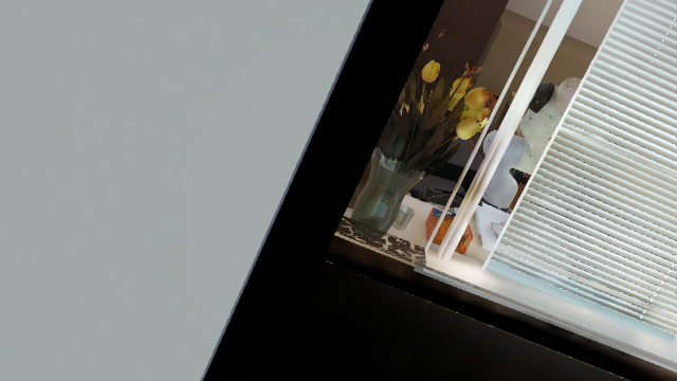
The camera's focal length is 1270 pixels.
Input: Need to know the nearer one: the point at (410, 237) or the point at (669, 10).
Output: point at (669, 10)
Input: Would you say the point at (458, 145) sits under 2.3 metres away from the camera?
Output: No.
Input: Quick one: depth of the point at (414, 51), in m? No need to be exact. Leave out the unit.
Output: 2.9
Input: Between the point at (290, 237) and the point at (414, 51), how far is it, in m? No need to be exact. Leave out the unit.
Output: 0.6
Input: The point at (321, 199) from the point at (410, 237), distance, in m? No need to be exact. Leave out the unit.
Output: 0.5
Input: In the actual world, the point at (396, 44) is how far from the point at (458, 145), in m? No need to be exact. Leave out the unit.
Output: 0.4
